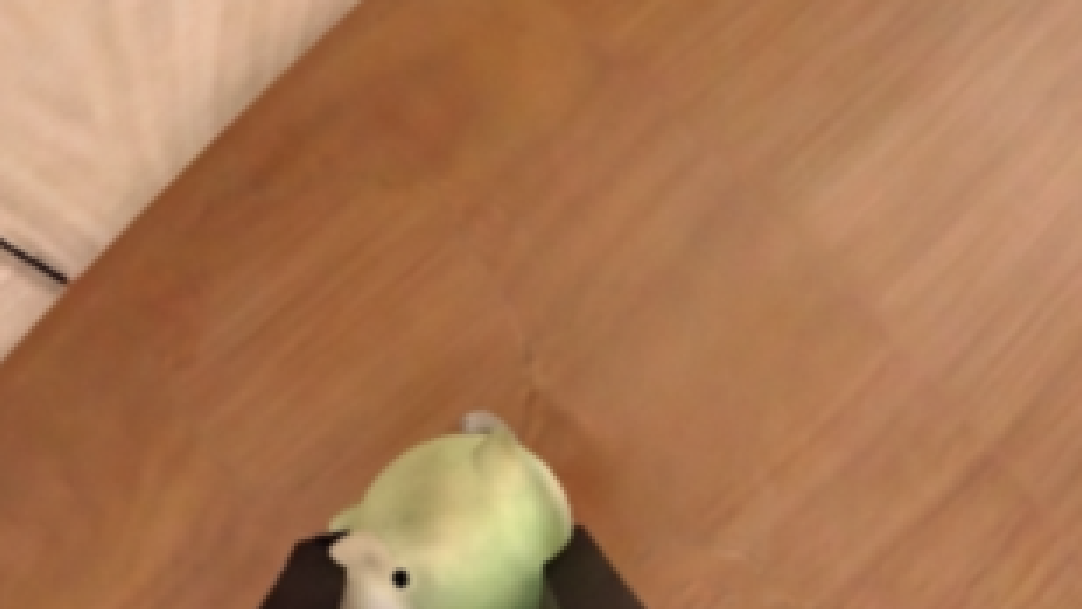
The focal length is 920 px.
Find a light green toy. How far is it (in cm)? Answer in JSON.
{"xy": [453, 600], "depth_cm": 13.8}
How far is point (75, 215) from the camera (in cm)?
17.0
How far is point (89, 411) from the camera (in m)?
0.22
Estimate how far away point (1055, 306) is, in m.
0.21
